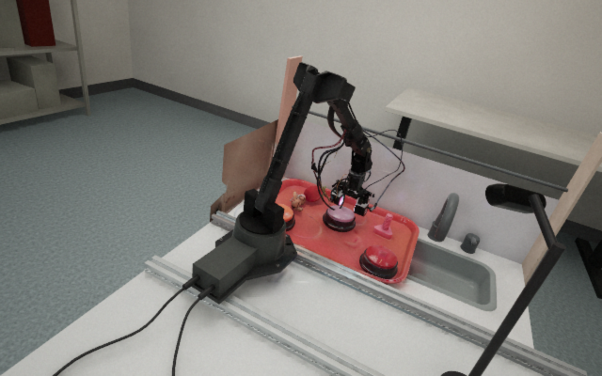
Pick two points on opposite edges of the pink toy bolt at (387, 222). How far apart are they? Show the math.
Physical span ≈ 6.2 cm
Opposite edges: (381, 236), (391, 215)
Span in pixels = √((391 − 381)² + (236 − 215)²) = 23 px
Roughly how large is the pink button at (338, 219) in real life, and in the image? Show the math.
Physical span ≈ 8.3 cm
Opposite edges: (322, 219), (355, 219)
Span in pixels = 355 − 322 = 33 px
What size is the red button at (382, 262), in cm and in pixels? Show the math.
Physical span ≈ 8.8 cm
Opposite edges: (361, 254), (397, 268)
Span in pixels = √((397 − 361)² + (268 − 254)²) = 39 px
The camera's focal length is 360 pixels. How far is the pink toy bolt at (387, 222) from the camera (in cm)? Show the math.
Distance = focal length × physical span / span in pixels = 360 × 6.2 / 23 = 97.0 cm
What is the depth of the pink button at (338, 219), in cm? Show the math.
Distance = focal length × physical span / span in pixels = 360 × 8.3 / 33 = 90.5 cm
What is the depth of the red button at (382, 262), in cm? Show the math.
Distance = focal length × physical span / span in pixels = 360 × 8.8 / 39 = 81.2 cm
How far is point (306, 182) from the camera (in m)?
1.086
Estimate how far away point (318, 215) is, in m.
0.965
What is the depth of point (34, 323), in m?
1.366
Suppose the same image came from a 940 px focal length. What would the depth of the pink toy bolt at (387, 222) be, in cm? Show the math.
Distance = focal length × physical span / span in pixels = 940 × 6.2 / 23 = 253.4 cm
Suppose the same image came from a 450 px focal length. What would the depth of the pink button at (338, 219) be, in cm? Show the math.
Distance = focal length × physical span / span in pixels = 450 × 8.3 / 33 = 113.2 cm
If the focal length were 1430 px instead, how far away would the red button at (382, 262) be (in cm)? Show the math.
Distance = focal length × physical span / span in pixels = 1430 × 8.8 / 39 = 322.7 cm
